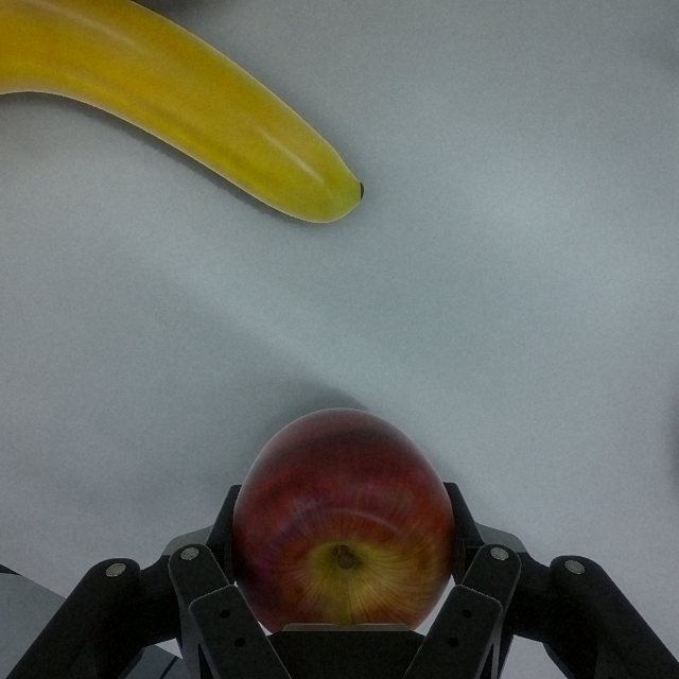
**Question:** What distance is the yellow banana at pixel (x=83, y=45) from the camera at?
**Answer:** 141 mm.

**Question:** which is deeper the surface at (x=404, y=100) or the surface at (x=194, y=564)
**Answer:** The surface at (x=404, y=100).

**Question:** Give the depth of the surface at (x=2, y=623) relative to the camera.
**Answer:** 351 mm.

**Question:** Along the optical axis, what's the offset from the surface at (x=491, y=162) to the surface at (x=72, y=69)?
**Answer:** -36 mm.

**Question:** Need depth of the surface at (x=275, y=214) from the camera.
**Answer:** 187 mm.

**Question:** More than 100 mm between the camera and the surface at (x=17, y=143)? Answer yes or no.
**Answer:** Yes.

